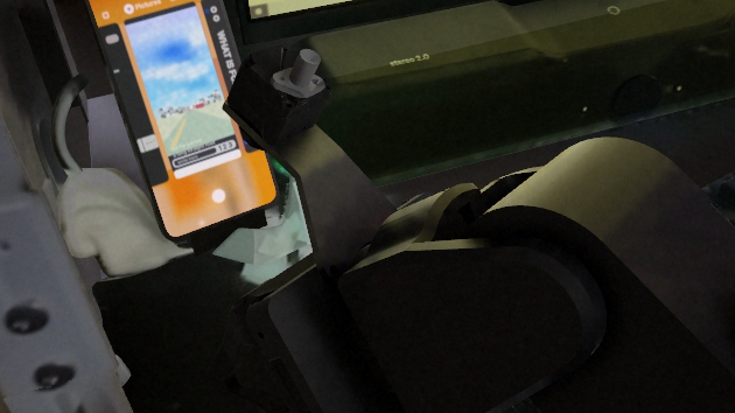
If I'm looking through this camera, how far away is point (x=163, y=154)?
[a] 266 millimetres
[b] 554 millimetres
[b]
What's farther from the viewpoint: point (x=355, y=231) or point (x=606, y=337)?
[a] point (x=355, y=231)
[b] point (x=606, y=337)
[a]
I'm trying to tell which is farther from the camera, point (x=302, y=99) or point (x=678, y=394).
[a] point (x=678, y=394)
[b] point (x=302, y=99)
[b]
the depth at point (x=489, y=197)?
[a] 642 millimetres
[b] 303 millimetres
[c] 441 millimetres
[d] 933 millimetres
[b]
